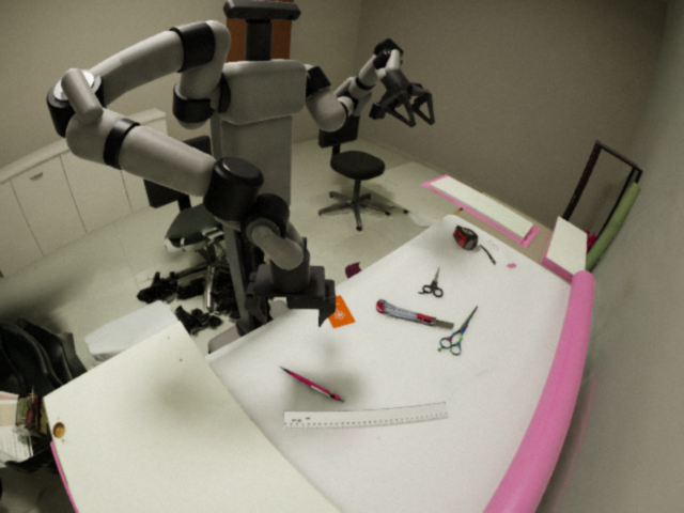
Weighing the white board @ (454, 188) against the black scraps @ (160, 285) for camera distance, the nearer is the white board.
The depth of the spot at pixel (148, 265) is 187 cm.
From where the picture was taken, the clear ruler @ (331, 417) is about 48 cm away.
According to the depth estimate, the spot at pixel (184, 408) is 44 cm from the camera.
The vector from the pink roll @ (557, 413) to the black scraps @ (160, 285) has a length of 195 cm.
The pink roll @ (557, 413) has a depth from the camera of 41 cm.
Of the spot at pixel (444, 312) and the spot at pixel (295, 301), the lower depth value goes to the spot at pixel (295, 301).
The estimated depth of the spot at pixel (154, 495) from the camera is 30 cm.
